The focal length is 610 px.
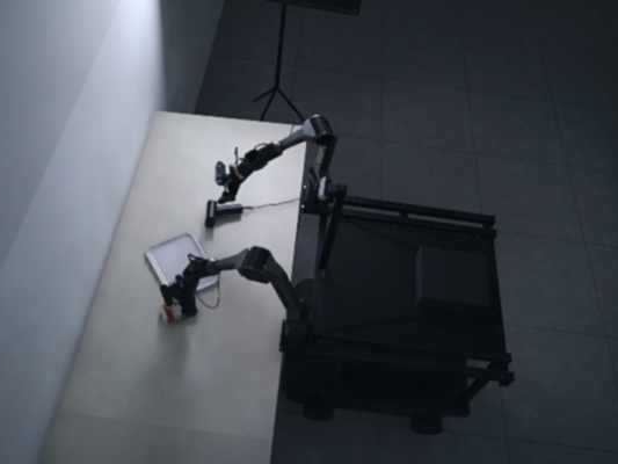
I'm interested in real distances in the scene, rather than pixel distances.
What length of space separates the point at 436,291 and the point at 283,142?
0.79 m

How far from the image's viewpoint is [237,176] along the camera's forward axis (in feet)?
7.18

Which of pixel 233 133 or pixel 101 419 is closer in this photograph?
pixel 101 419

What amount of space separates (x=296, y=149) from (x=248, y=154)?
581 mm

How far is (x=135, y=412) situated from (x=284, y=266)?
755 mm

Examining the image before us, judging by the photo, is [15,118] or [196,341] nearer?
[15,118]

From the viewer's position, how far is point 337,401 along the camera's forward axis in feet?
8.79

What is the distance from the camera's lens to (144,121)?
8.427ft

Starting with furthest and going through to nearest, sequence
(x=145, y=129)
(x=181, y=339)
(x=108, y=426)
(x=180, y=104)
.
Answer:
(x=180, y=104) > (x=145, y=129) > (x=181, y=339) > (x=108, y=426)

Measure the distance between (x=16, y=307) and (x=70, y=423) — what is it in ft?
1.82

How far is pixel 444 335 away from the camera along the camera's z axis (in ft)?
7.36

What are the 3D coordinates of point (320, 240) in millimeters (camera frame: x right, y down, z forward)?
(46, 35, 2434)

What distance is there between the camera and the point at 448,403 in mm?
2617

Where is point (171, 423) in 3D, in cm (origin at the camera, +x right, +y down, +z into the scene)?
(-44.3, 61.6, 193.6)

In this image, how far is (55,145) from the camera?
5.342ft

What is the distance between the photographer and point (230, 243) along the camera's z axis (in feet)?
7.75

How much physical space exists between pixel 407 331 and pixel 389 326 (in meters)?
0.07

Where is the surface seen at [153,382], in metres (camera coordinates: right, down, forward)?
(-0.517, 0.500, 2.007)

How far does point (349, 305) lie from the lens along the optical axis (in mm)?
2270

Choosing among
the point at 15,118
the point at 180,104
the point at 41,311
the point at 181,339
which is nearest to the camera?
the point at 15,118

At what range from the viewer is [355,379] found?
2628 mm

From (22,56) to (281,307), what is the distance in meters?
1.22
